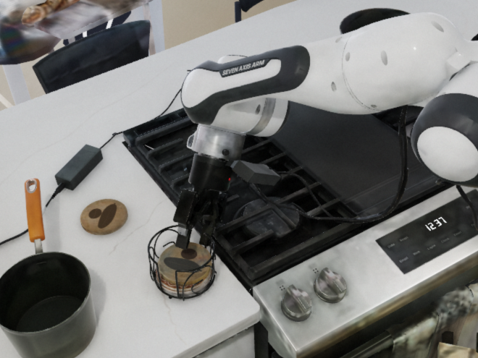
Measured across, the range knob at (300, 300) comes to 53 mm.
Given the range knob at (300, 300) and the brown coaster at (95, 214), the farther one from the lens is the brown coaster.
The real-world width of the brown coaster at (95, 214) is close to 101 mm.
